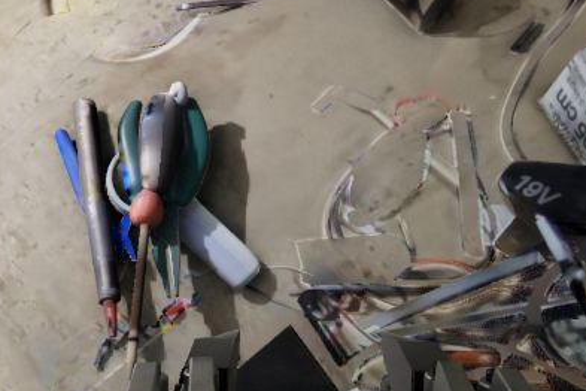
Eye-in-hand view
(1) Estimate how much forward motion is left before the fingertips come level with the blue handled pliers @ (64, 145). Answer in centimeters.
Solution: About 26.3 centimeters along the axis.
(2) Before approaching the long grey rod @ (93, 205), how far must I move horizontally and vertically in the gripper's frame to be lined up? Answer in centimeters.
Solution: It's 14.4 centimeters to the left and 2.8 centimeters up.
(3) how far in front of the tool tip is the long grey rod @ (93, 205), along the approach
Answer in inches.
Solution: The long grey rod @ (93, 205): 8.9 inches.
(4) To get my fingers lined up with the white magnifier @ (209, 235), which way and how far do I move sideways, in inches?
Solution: Roughly 2.4 inches to the left.
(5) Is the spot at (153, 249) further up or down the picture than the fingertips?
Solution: In the picture, the spot at (153, 249) appears further up.
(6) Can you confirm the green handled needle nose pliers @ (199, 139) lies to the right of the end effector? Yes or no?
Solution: No
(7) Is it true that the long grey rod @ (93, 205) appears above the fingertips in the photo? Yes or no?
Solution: Yes.
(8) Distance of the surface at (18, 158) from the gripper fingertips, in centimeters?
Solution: 35.5 centimeters, roughly.
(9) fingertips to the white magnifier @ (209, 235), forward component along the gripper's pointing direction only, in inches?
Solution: The white magnifier @ (209, 235) is 9.1 inches ahead.
